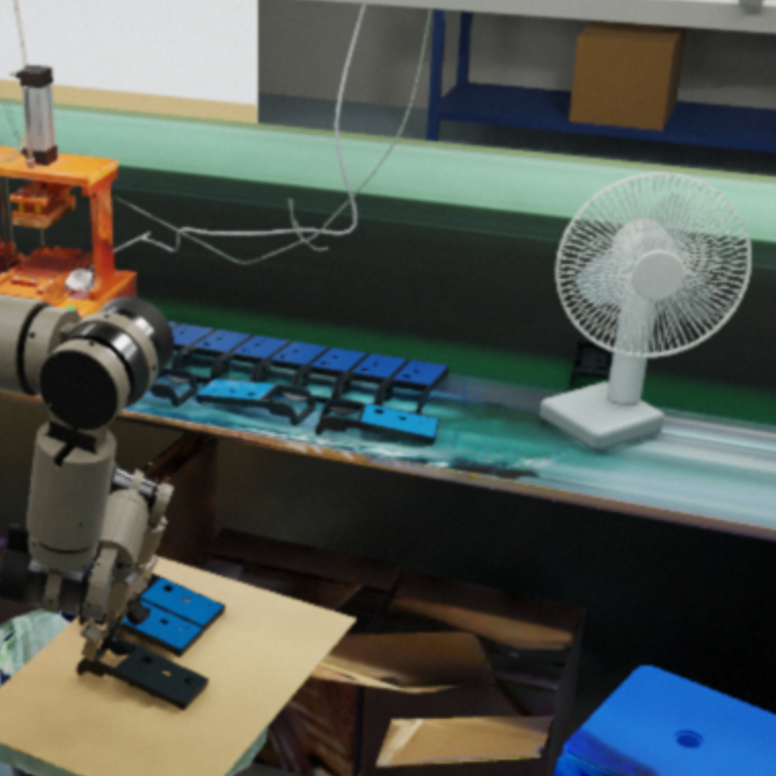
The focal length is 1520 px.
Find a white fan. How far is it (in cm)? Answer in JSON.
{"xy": [633, 418], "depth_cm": 252.7}
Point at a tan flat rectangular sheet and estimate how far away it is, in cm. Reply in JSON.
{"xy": [238, 664], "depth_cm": 244.4}
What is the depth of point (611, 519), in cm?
371.6
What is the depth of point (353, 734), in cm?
280.4
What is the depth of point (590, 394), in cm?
261.0
